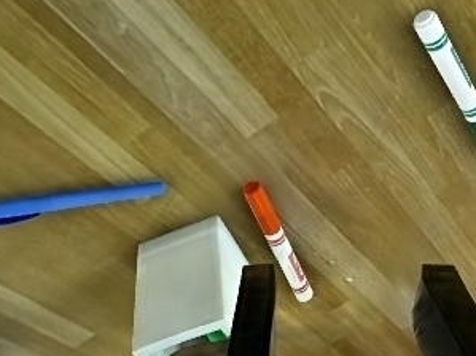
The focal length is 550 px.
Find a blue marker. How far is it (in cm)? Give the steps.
Pixel: (110, 193)
Opposite edges: (50, 202), (165, 188)
Span in the image = sqrt((165 - 50)^2 + (202 - 188)^2) = 116 px
True span: about 7.6 cm
Distance from the camera = focal length * true span / span in the image = 550 * 7.6 / 116 = 36.0 cm
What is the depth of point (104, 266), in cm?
43.2
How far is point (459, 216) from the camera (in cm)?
46.7
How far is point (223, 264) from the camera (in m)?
0.384
